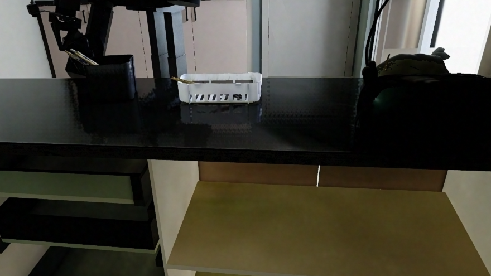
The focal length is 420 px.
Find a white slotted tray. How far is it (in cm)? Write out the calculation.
Location: (254, 86)
Edges: (177, 88), (261, 88)
Span in pixels = 261 - 177 = 84 px
True span ≈ 25.1 cm
Distance = focal length × true span / span in pixels = 420 × 25.1 / 84 = 125.5 cm
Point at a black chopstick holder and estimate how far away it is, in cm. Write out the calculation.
Location: (118, 83)
Edges: (87, 80), (135, 76)
Span in pixels = √((135 - 87)² + (80 - 76)²) = 48 px
True span ≈ 15.7 cm
Distance = focal length × true span / span in pixels = 420 × 15.7 / 48 = 137.4 cm
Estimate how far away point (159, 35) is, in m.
1.830
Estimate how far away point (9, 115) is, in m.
1.310
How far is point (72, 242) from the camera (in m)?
1.360
